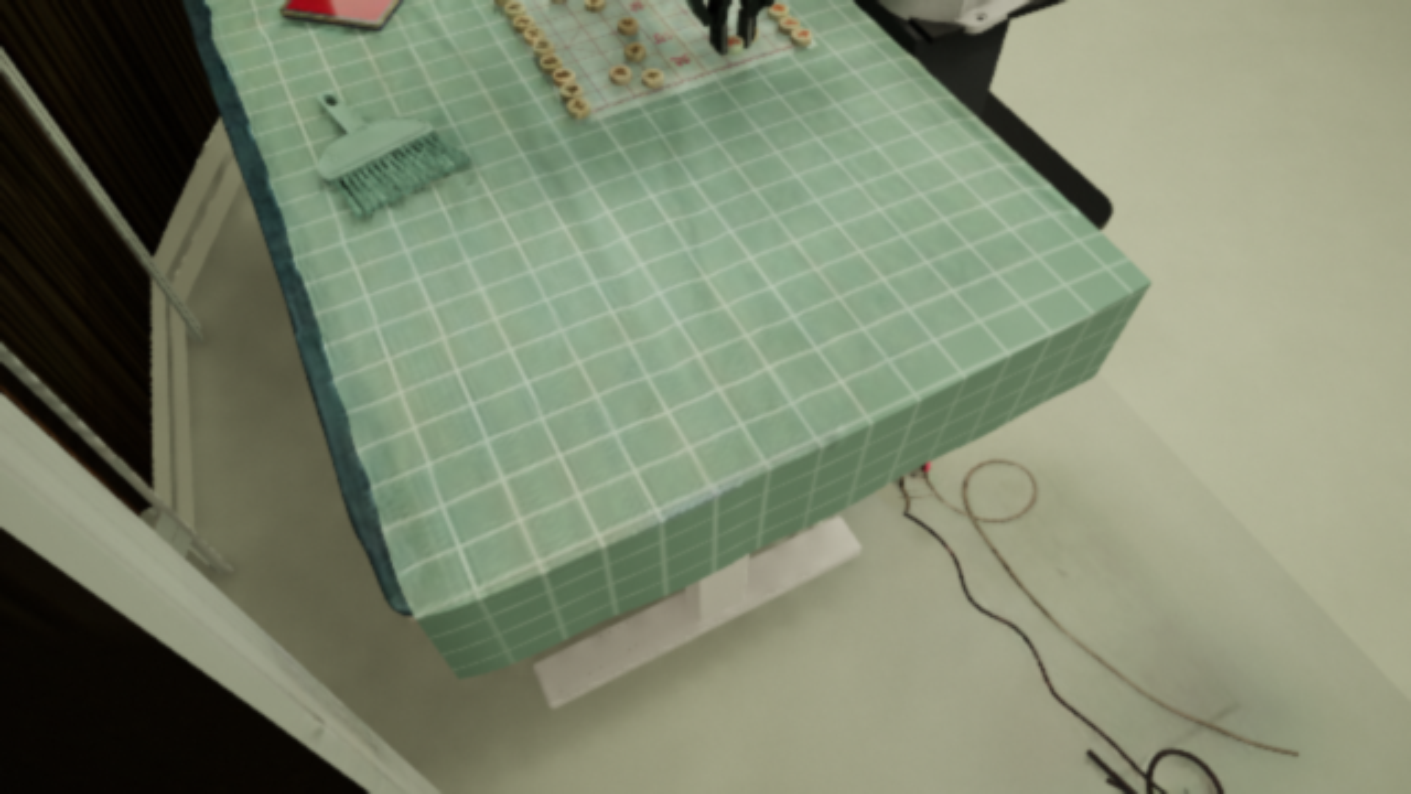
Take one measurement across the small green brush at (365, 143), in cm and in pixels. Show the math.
True size: about 11.9 cm
Edges: (317, 169), (416, 116)
Apparent size = sqrt((416 - 317)^2 + (169 - 116)^2) = 112 px
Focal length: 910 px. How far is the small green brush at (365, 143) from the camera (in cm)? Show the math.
Distance from the camera = focal length * true size / apparent size = 910 * 11.9 / 112 = 96.7 cm
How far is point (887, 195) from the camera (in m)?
0.91
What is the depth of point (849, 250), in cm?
87.0
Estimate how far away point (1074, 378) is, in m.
0.94
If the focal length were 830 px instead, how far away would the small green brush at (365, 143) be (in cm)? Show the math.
Distance from the camera = focal length * true size / apparent size = 830 * 11.9 / 112 = 88.2 cm
